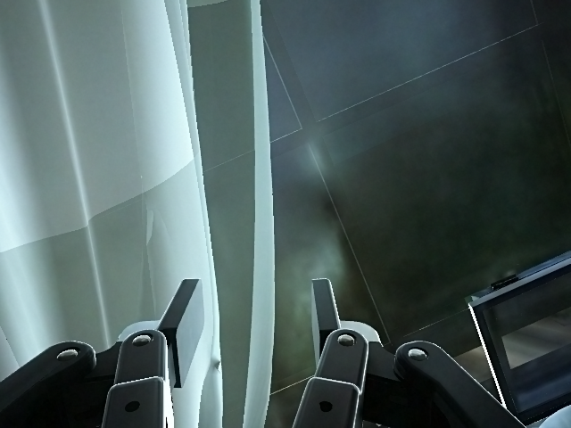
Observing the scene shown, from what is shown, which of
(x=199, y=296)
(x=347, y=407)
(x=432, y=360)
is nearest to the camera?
(x=347, y=407)

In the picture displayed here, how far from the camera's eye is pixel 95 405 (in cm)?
10.8

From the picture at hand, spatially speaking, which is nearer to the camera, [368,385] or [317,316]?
[368,385]

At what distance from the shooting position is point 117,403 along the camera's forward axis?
8.5 cm

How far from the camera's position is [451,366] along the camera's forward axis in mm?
103

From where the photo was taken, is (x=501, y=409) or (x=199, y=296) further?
(x=199, y=296)

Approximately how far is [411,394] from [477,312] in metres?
0.378

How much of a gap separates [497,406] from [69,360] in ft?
0.346

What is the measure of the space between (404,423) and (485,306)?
37.7 centimetres

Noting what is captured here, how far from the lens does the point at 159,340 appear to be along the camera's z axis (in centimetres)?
11.2

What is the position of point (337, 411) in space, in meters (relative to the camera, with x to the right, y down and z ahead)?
(0.011, 0.041, 0.083)

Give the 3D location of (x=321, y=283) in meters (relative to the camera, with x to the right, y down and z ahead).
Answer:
(0.013, 0.026, 0.149)

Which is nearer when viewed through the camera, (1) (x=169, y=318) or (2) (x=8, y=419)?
(2) (x=8, y=419)

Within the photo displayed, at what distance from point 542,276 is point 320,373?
1.407ft

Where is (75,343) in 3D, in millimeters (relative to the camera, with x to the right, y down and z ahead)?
(-58, 36, 111)

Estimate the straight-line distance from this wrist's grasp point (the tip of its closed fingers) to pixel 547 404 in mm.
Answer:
447

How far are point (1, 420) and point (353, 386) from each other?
7.8cm

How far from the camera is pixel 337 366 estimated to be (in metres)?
0.103

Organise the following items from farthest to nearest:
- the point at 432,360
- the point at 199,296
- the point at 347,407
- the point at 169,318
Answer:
the point at 199,296
the point at 169,318
the point at 432,360
the point at 347,407

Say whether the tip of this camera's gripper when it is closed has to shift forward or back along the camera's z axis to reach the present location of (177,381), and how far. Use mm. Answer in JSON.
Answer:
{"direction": "back", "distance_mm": 35}

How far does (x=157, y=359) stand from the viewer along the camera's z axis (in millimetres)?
104

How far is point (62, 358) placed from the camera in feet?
0.345

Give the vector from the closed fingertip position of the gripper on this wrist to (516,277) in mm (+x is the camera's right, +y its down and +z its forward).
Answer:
(269, 38, 286)

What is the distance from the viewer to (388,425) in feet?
0.361

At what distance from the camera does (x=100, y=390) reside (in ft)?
0.351

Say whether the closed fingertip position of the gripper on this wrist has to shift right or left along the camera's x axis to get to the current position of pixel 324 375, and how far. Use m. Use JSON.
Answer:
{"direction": "right", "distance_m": 0.021}

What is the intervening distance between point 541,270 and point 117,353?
0.472 meters
